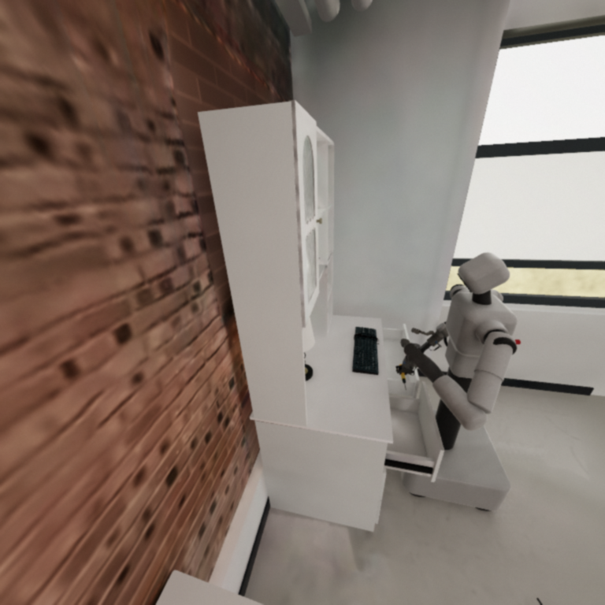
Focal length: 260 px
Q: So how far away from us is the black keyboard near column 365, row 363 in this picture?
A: 144cm.
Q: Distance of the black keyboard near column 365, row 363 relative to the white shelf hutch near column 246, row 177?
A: 112cm.
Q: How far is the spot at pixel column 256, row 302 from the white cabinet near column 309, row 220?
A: 34cm.
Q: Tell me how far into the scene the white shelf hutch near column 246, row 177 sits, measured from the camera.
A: 71cm.
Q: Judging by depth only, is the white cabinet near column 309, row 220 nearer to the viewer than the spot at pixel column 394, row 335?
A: Yes.
